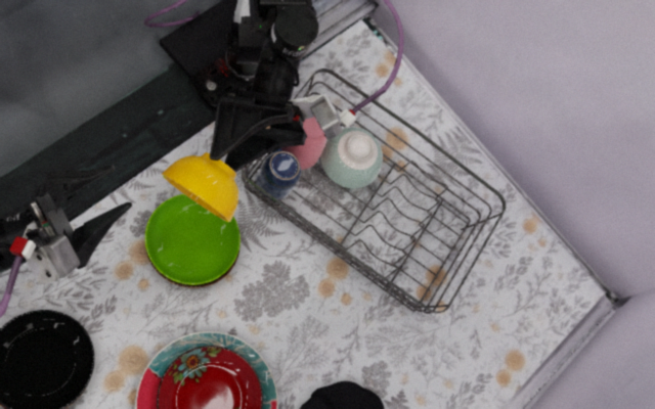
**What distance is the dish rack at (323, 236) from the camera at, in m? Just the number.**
1.17

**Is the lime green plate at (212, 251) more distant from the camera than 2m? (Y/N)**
N

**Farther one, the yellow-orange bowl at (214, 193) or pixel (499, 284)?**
pixel (499, 284)

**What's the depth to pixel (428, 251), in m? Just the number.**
1.31

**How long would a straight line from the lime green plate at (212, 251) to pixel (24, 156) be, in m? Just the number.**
0.34

